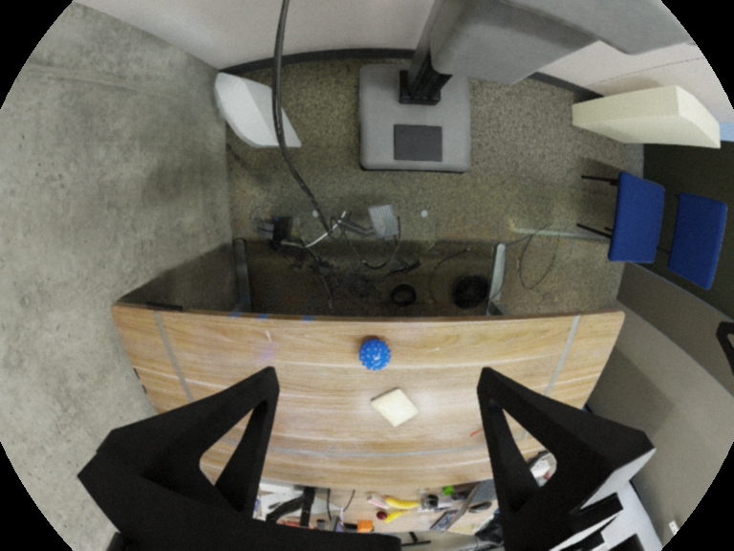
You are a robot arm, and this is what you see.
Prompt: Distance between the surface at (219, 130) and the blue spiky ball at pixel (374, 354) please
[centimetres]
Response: 129.2 centimetres

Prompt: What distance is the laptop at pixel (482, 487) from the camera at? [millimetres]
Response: 852 millimetres

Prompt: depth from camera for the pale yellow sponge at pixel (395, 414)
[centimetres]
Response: 61.5 centimetres

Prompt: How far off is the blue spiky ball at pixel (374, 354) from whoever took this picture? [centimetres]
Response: 50.9 centimetres

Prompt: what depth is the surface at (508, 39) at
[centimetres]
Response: 22.2 centimetres

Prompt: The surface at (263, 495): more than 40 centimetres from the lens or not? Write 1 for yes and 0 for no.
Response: 1

